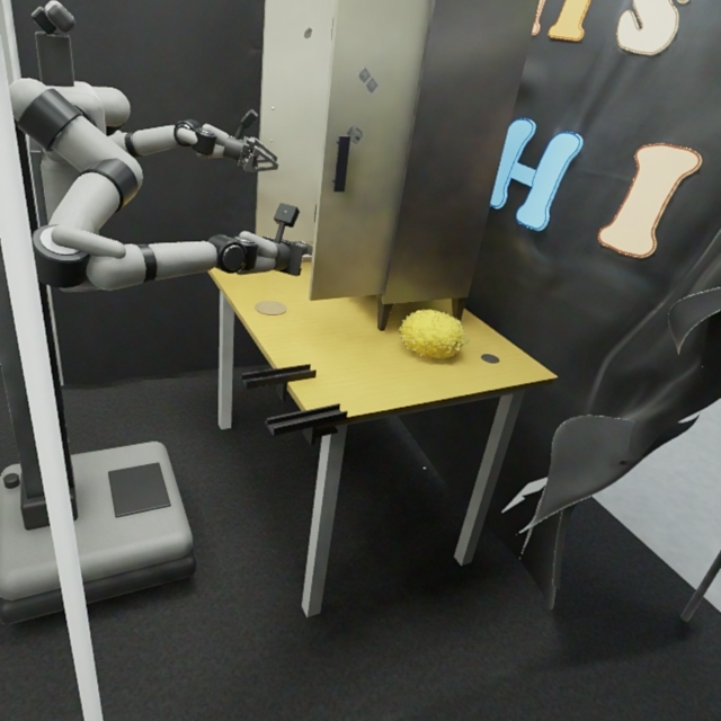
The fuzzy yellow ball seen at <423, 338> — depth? 1.52 meters.
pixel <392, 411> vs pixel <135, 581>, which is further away Pixel <135, 581>.
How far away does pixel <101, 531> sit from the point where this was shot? 1.59 meters.
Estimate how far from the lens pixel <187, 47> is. 2.04 meters.
